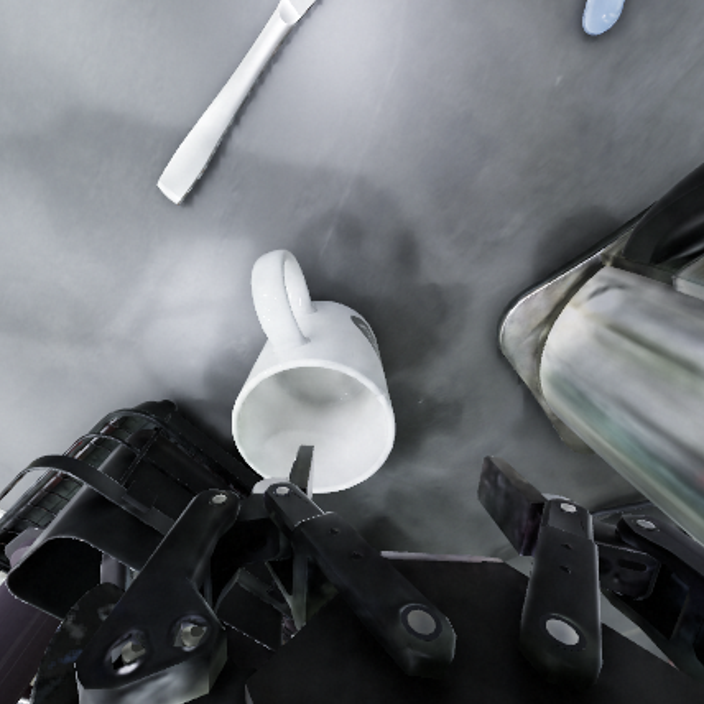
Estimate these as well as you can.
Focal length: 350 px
alignment move for the black dish rack @ x=115, y=494, in millimeters?
Go 145mm left and 29mm down.

For the fingertips to meet the thin utensil @ x=231, y=99, what sideways, vertical and forward/back shift is required, in millimeters?
Approximately 86mm left, 180mm up and 79mm forward.

What distance along the pointing axis separates the jaws from the white mug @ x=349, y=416, in millimeters?
Something like 95mm.

The white mug, relative to the gripper: left side or right side?
Left, judging by the image.

After a 70mm push forward along its pointing axis, is the end effector still shy of pixel x=413, y=518? Answer yes or no.
yes

Quick sanity check: is pixel x=642, y=384 closer than 65mm to the end effector tips? Answer yes or no.
no

How far am I from pixel x=185, y=290, measured at the fingertips, in millimeters?
About 194mm.

Left or right of the gripper: pixel x=413, y=518?
The answer is right.

